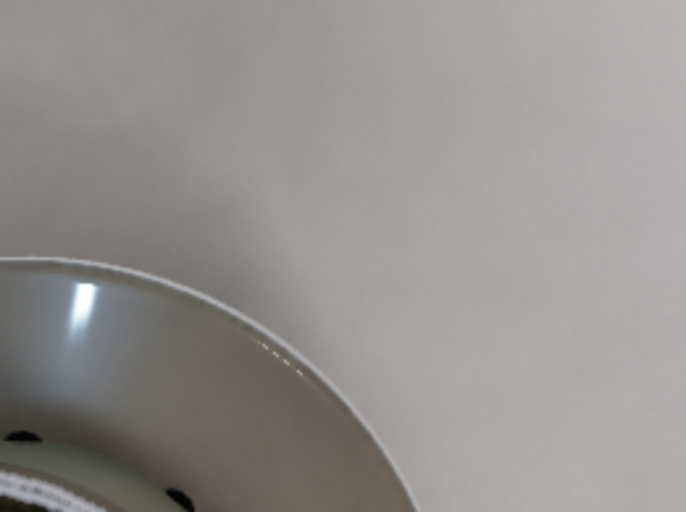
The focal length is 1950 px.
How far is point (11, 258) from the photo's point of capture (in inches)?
6.35

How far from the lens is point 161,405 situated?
0.511 feet

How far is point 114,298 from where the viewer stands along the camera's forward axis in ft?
0.519

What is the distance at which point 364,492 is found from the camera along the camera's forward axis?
0.157 metres

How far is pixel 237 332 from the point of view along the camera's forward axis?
15.8cm

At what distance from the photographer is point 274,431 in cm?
15.7

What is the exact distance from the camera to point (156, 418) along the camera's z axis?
15.6 centimetres

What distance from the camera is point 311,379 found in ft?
0.519
